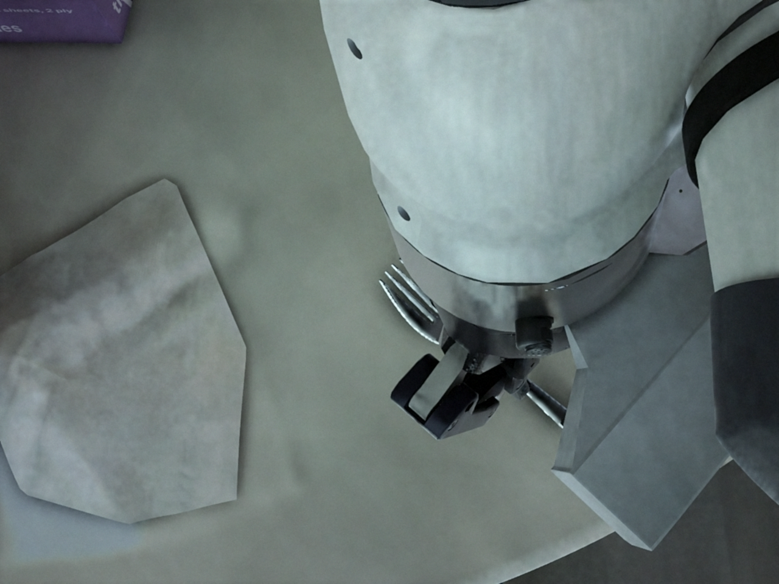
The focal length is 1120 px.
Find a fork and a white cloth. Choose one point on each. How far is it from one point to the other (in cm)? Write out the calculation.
Fork: pixel (409, 313), depth ≈ 60.5 cm
White cloth: pixel (141, 441), depth ≈ 59.5 cm
Offset in the image plane ≈ 15.8 cm
Depth offset = 60.5 − 59.5 = 1.0 cm
Total distance = √(offset in the image plane² + depth offset²) = √(15.8² + 1.0²) = 15.8 cm
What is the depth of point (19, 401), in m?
0.598
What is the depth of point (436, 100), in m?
0.225
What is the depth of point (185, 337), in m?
0.616
